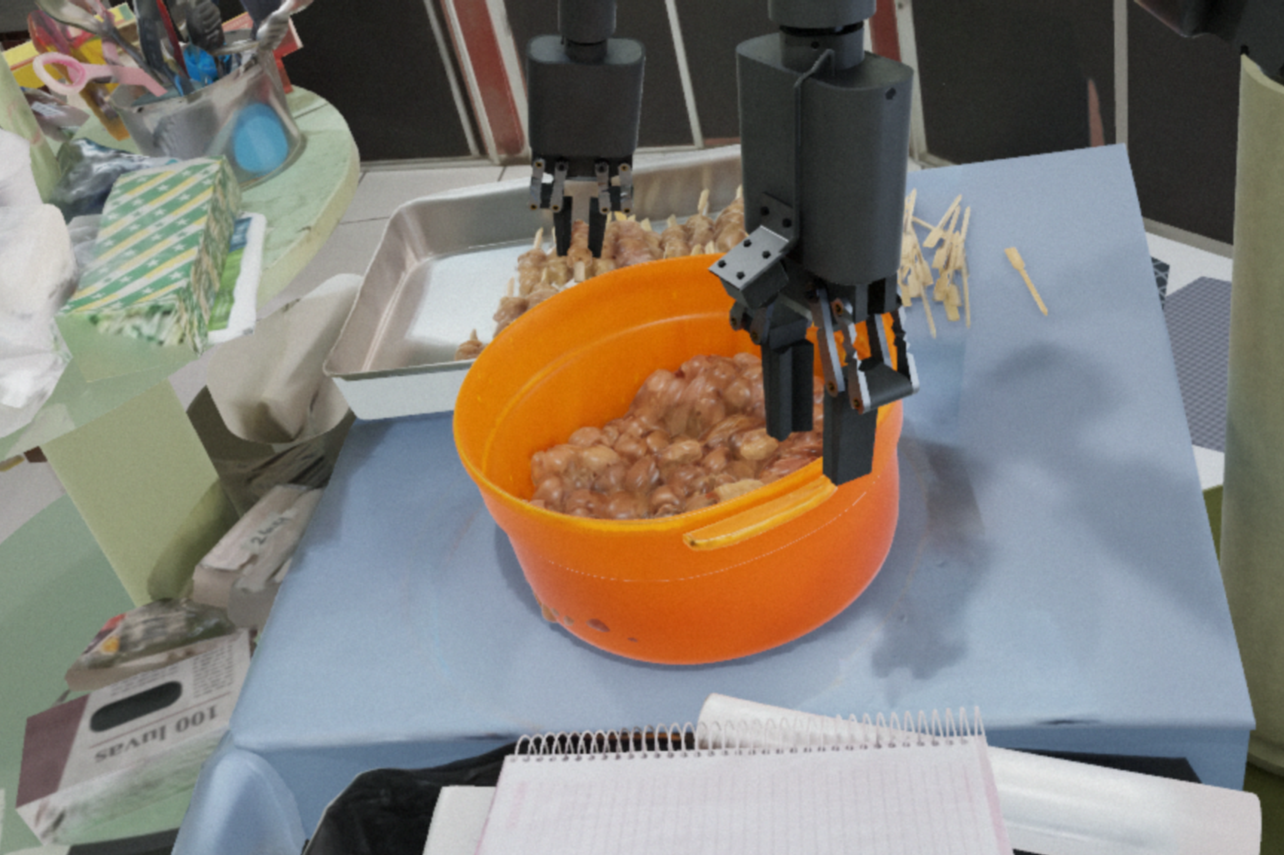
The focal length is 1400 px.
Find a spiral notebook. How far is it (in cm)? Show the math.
Position in the image: (853, 820)
Edge pixels: (498, 781), (995, 781)
Span in the image = 995 − 498 = 497 px
Physical span ≈ 26.9 cm
Depth = focal length × physical span / span in the image = 1400 × 26.9 / 497 = 75.8 cm
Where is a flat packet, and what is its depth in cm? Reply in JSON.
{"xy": [222, 327], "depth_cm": 89.1}
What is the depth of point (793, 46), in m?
0.617
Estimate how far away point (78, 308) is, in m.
0.844
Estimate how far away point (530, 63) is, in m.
1.145
